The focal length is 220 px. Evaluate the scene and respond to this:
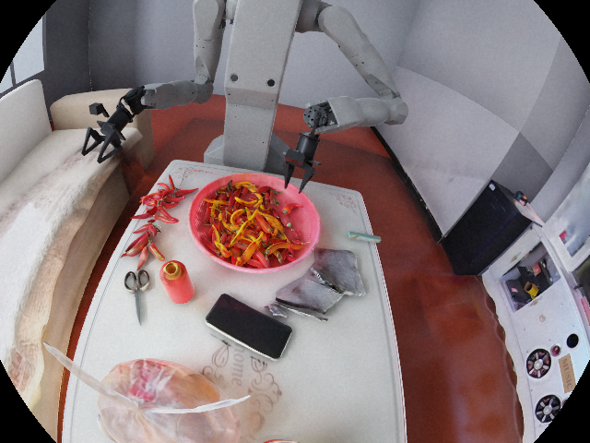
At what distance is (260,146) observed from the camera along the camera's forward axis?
83.7 centimetres

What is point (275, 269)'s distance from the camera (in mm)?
484

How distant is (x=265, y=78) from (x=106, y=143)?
1.631ft

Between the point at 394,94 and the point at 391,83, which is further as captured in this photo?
the point at 394,94

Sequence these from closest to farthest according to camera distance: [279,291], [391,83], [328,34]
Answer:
[279,291] → [328,34] → [391,83]

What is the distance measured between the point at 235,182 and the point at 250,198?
82 millimetres

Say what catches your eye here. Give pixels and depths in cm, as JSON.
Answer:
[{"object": "grey cloth", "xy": [324, 272], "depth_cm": 53.9}, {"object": "red thread spool", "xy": [176, 275], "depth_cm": 36.3}, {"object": "pink basket", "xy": [308, 233], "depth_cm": 63.1}, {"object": "black phone", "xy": [244, 329], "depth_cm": 41.0}]

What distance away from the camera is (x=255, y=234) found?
0.552 meters

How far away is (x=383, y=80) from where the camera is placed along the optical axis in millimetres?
669

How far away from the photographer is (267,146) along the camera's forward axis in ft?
2.757

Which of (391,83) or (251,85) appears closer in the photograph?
(251,85)

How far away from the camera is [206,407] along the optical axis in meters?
0.172

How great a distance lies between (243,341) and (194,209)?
365 mm

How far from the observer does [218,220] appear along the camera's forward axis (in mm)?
595

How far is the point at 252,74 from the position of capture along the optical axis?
0.584m

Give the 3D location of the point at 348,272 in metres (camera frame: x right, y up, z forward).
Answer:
(0.138, -0.133, 0.563)

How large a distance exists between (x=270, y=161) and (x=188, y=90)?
1.737 feet

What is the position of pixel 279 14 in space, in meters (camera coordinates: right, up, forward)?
(-0.043, 0.590, 0.446)
